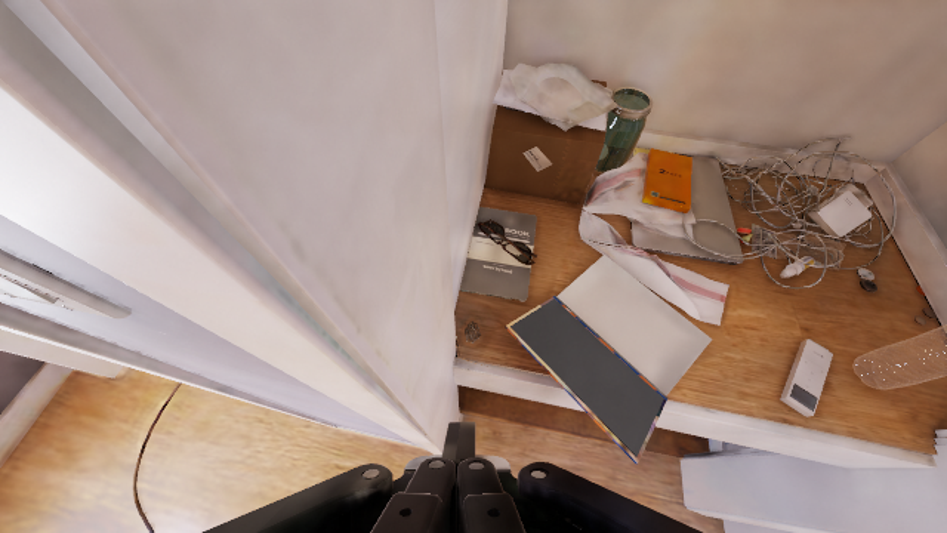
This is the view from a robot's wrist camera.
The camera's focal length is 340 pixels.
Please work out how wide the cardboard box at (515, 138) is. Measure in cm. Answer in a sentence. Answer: Edge to edge, the cardboard box at (515, 138) spans 21.3 cm.
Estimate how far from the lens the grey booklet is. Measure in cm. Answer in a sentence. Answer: The depth of the grey booklet is 67.6 cm.
